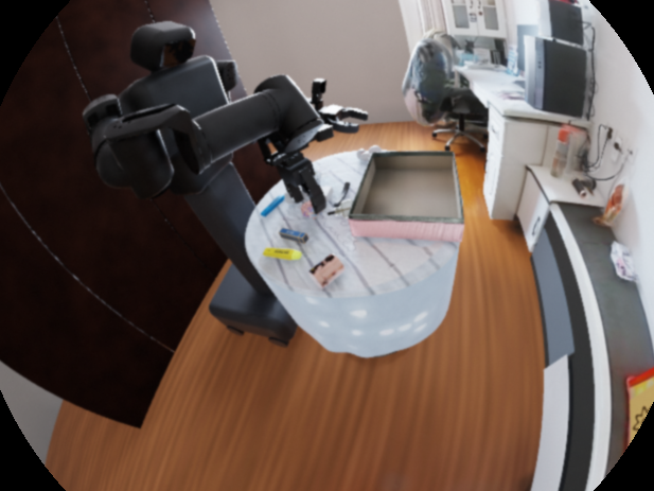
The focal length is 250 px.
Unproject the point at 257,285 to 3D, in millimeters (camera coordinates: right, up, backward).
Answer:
(-306, -175, -1041)

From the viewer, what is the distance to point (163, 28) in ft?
1.115

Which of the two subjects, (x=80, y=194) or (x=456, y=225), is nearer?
(x=456, y=225)

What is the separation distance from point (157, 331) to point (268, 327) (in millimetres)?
792

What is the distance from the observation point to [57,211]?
2.034ft

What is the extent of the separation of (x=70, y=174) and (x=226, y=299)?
3.331ft

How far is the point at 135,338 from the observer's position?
1013mm

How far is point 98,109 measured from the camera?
293 millimetres

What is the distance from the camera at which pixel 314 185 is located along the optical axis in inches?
20.93

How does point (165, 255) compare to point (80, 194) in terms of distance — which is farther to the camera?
point (165, 255)

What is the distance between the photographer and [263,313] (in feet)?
3.310

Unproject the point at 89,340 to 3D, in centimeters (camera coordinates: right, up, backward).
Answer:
(-117.7, -46.6, -75.1)

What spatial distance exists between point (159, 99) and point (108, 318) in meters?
1.111

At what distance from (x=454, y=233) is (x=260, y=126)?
400mm

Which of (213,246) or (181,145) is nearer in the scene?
(181,145)

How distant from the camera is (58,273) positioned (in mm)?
633

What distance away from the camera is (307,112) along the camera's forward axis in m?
0.365
